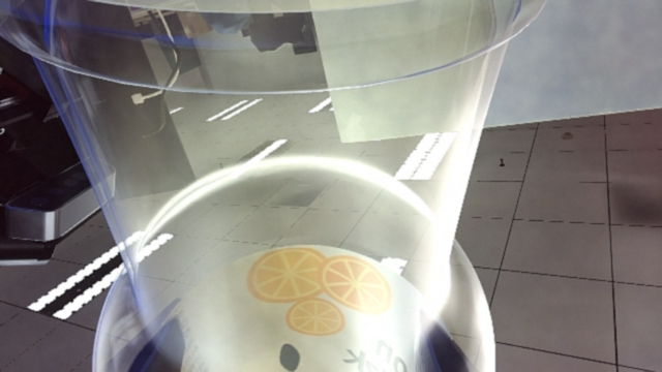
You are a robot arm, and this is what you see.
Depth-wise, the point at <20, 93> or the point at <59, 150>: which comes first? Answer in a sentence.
Of the point at <20, 93> and the point at <59, 150>, the lower depth value goes to the point at <20, 93>.
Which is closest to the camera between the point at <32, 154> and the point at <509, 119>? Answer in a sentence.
Between the point at <32, 154> and the point at <509, 119>, the one closer to the camera is the point at <509, 119>.
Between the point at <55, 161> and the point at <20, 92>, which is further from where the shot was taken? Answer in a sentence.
In this photo, of the point at <20, 92> and the point at <55, 161>, the more distant one is the point at <55, 161>.
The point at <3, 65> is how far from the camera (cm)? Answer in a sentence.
The point at <3, 65> appears at a camera distance of 29.4 cm.
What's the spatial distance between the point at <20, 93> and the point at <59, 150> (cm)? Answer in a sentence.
The estimated distance from the point at <59, 150> to the point at <20, 93> is 107.5 cm.
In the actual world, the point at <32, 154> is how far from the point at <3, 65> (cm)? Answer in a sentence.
The point at <32, 154> and the point at <3, 65> sit about 117.9 cm from each other.
